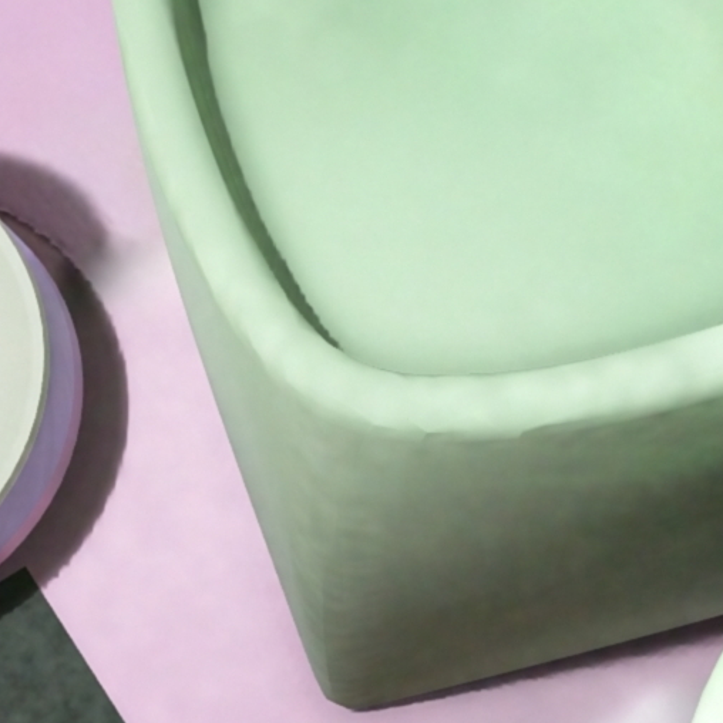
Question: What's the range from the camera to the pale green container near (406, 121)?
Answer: approx. 27.7 cm

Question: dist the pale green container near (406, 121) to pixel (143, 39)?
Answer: approx. 3.0 cm

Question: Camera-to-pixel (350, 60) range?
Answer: approx. 28.1 cm

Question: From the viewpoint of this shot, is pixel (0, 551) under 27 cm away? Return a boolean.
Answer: false

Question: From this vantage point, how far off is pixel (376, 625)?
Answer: approx. 30.3 cm

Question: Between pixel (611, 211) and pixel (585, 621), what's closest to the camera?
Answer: pixel (611, 211)

